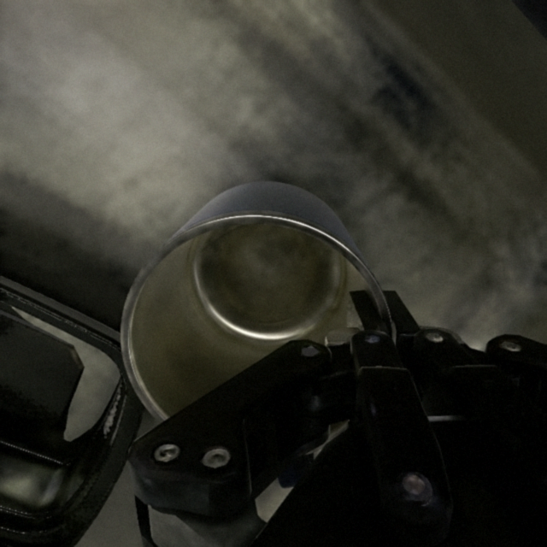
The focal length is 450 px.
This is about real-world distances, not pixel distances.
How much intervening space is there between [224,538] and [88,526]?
215 mm

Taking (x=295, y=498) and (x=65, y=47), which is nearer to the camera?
(x=295, y=498)

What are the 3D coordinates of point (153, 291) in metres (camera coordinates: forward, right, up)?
(0.165, -0.044, -0.006)

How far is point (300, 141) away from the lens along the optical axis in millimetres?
232

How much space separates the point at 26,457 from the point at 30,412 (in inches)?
1.29

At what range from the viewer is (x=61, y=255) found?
0.830ft

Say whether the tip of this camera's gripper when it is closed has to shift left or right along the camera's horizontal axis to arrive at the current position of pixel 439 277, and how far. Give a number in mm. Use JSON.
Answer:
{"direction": "right", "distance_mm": 58}

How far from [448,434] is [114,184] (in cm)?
20.6

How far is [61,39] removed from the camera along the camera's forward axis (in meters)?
0.216

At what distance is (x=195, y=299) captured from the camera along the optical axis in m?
0.227

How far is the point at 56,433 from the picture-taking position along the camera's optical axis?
0.954ft

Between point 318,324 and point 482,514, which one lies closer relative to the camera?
point 482,514

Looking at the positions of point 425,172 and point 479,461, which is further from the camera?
point 425,172

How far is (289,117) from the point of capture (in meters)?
0.228

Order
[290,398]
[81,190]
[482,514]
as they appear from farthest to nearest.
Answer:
[81,190] > [290,398] > [482,514]

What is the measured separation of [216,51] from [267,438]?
0.611ft

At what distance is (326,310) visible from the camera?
230 millimetres

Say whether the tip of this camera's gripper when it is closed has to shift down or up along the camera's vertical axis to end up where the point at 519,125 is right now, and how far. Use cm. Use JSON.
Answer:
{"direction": "up", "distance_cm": 7.8}

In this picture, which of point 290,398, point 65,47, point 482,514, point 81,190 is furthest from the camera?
point 81,190

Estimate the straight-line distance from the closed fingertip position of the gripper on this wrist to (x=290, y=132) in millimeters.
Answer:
110

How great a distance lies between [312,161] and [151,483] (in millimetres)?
187

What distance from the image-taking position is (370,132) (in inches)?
9.07

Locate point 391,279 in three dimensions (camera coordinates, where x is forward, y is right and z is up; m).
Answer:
(0.257, 0.068, -0.004)

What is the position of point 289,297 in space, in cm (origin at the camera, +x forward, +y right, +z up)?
(22.8, 0.8, -1.2)

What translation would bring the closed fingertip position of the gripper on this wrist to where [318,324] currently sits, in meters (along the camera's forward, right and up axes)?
(0.059, -0.014, -0.010)

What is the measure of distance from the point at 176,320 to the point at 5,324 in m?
0.134

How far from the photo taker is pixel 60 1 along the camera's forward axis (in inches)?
8.28
